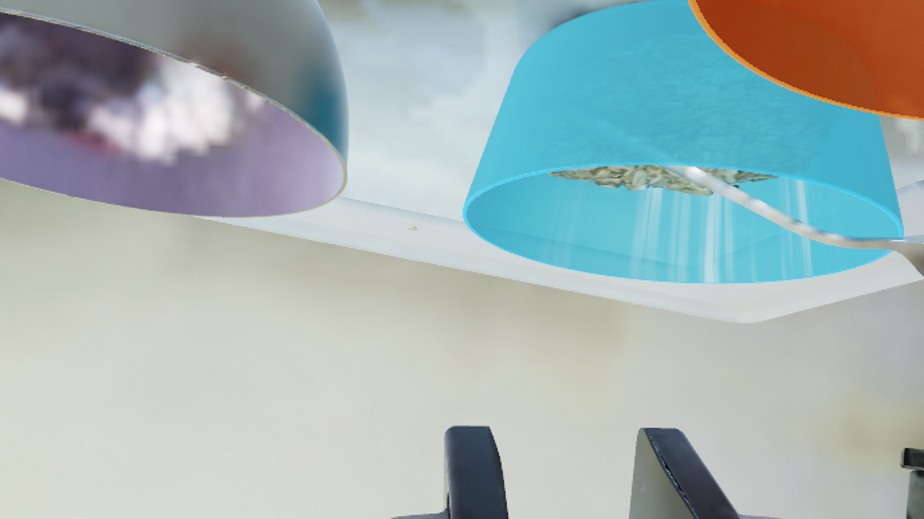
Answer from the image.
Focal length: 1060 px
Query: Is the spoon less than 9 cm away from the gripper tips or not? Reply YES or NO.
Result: NO
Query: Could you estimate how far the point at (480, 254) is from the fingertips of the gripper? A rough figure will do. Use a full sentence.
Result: The gap between the jaw tips and the point at (480, 254) is about 41 cm.
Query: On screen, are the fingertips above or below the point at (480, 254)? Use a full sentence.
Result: The fingertips appear below the point at (480, 254) in the picture.
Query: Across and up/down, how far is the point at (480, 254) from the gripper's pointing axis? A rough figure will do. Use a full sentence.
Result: In the gripper frame, pointing the fingers straight at the point at (480, 254) calls for a shift of 2 cm to the right and 6 cm down.
